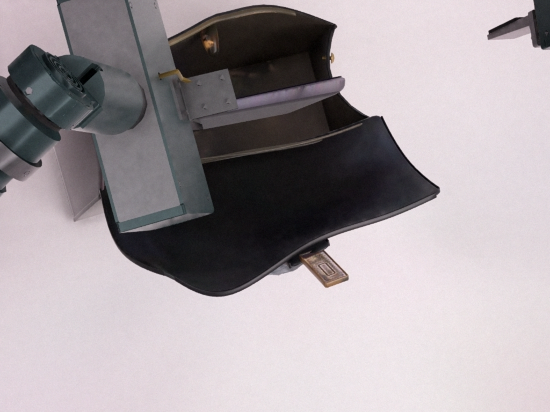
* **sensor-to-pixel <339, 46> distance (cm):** 128.8
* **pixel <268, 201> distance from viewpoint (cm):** 108.8
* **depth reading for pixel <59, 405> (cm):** 118.4
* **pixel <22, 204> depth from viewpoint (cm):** 119.7
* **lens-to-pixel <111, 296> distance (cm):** 120.7
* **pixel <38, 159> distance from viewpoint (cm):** 74.1
